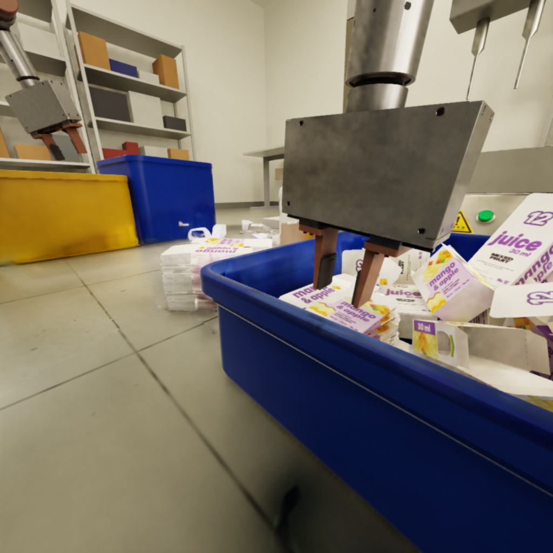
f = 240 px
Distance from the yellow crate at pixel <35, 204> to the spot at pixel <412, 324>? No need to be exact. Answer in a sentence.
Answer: The real-world distance between the spot at pixel <412, 324> and the yellow crate at pixel <35, 204> is approximately 118 cm.
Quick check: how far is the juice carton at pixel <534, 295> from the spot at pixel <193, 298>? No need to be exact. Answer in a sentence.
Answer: Measured in 3D, the distance from the juice carton at pixel <534, 295> to the spot at pixel <193, 298> is 47 cm.
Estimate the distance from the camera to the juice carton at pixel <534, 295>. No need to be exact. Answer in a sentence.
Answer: Along the camera's viewing axis, the juice carton at pixel <534, 295> is 24 cm out.
